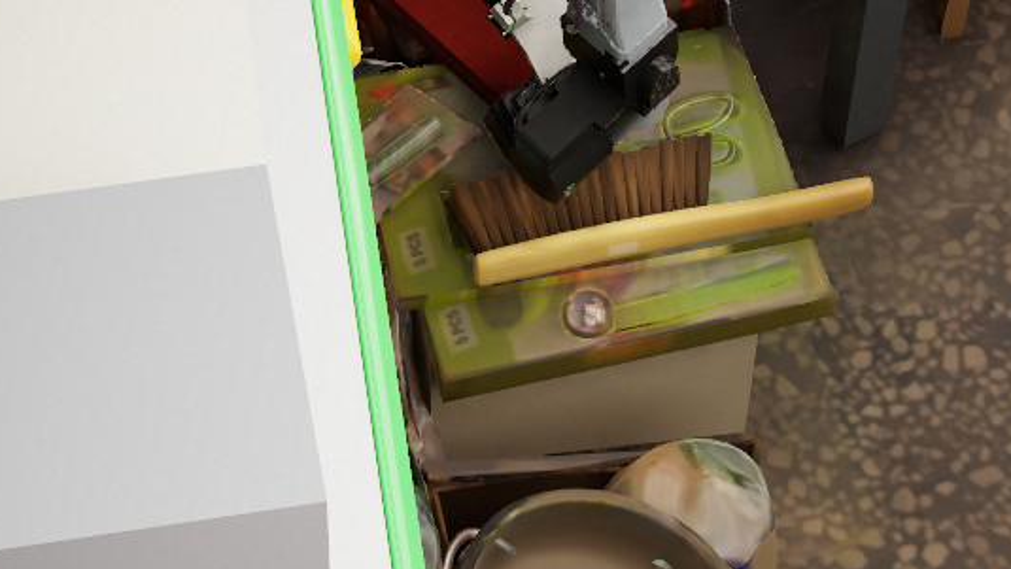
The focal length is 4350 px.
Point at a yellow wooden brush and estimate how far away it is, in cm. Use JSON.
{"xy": [666, 189], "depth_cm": 344.3}
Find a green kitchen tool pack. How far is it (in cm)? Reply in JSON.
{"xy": [541, 318], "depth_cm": 343.2}
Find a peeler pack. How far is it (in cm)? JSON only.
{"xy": [390, 135], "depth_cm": 348.3}
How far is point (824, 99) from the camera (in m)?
3.755
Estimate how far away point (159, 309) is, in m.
1.746
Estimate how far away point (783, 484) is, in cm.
362.0
